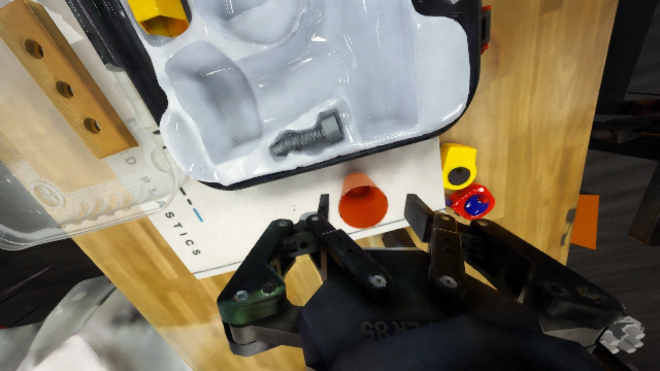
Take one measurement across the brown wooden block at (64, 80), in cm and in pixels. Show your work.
Real size ≈ 4.1 cm
Edge pixels: (45, 94), (84, 67)
Apparent size = sqrt((84 - 45)^2 + (94 - 67)^2) = 47 px
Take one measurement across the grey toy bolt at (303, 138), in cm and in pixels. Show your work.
Real size ≈ 5.2 cm
Edge pixels: (272, 151), (339, 124)
Apparent size = sqrt((339 - 272)^2 + (151 - 124)^2) = 72 px
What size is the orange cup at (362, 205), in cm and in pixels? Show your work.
Real size ≈ 4.5 cm
Edge pixels: (342, 185), (379, 222)
Apparent size = sqrt((379 - 342)^2 + (222 - 185)^2) = 52 px
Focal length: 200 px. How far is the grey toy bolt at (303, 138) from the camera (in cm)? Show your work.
Distance = focal length * real size / apparent size = 200 * 5.2 / 72 = 14.4 cm
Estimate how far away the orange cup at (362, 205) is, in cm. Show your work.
Distance = focal length * real size / apparent size = 200 * 4.5 / 52 = 17.3 cm
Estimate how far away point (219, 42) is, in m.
0.12
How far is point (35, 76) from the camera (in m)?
0.16
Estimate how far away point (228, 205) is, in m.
0.22
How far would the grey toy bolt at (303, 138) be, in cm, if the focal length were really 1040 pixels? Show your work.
Distance = focal length * real size / apparent size = 1040 * 5.2 / 72 = 75.1 cm
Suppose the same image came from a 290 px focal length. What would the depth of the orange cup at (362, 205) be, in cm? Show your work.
Distance = focal length * real size / apparent size = 290 * 4.5 / 52 = 25.1 cm
